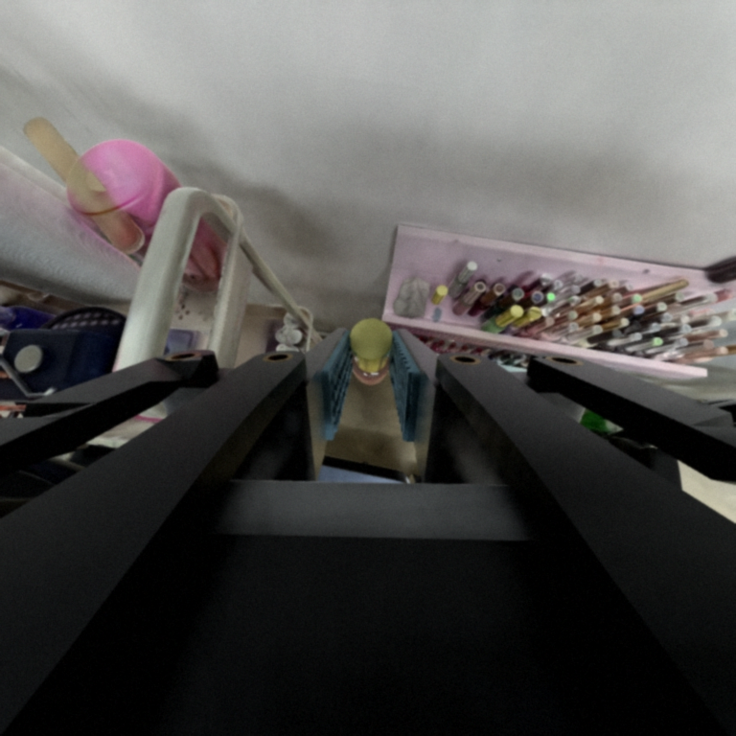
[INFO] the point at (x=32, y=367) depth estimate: 14.9 centimeters
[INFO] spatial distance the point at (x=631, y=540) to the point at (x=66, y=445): 5.1 centimeters
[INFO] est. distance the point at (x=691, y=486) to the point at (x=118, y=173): 113.9 centimeters
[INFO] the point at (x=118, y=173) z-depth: 15.4 centimeters
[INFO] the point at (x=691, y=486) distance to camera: 53.1 centimeters
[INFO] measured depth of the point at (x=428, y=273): 42.2 centimeters
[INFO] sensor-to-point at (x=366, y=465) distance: 87.4 centimeters
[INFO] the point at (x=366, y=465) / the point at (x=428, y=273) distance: 74.9 centimeters
